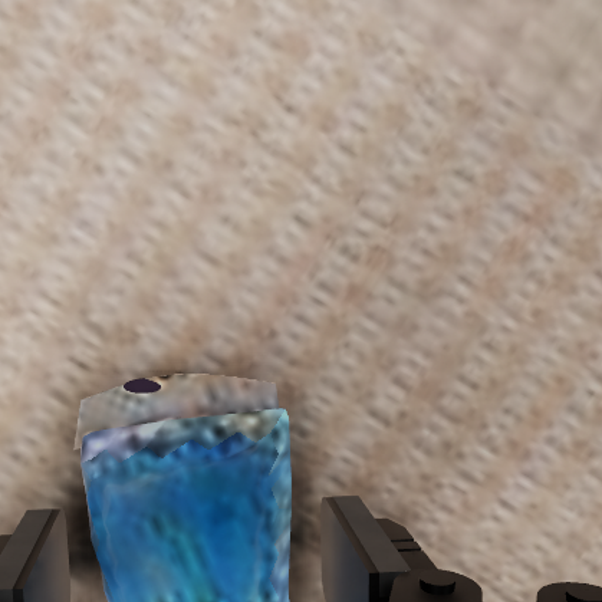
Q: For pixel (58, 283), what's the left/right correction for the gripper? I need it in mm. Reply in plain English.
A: Measured left/right from the fingertips, pixel (58, 283) sits 27mm left.
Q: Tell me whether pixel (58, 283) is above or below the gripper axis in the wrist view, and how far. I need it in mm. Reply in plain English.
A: In the eye-in-hand camera, the up/down gap between the gripper's aim and pixel (58, 283) is 53mm up.
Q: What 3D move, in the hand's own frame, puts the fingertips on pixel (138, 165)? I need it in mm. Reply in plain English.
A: For the jaws to reach pixel (138, 165), they need to travel 11mm left, 75mm up and 10mm forward.
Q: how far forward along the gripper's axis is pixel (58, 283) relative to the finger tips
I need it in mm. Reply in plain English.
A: Only counting the approach direction, pixel (58, 283) is forward of the fingertip plane by 11mm.
